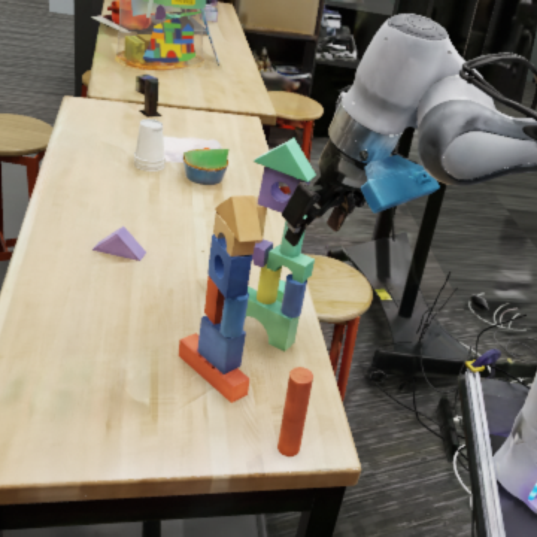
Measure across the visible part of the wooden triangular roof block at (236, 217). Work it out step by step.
Real span ≈ 7.1 cm
Edges: (233, 195), (241, 241)
Apparent span = √((241 - 233)² + (241 - 195)²) = 47 px
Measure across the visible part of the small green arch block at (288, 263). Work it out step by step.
Real span ≈ 8.3 cm
Edges: (268, 255), (311, 272)
Apparent span = √((311 - 268)² + (272 - 255)²) = 46 px
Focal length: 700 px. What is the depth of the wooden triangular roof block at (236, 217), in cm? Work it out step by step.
Depth = focal length × real span / apparent span = 700 × 7.1 / 47 = 105.7 cm
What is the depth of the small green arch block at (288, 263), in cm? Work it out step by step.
Depth = focal length × real span / apparent span = 700 × 8.3 / 46 = 126.3 cm
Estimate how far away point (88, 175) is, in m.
1.752
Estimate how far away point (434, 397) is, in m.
2.796
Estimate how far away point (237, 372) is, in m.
1.199
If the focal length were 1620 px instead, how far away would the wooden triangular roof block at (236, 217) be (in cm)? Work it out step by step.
Depth = focal length × real span / apparent span = 1620 × 7.1 / 47 = 244.7 cm
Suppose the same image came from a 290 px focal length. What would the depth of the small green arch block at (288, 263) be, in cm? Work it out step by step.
Depth = focal length × real span / apparent span = 290 × 8.3 / 46 = 52.3 cm
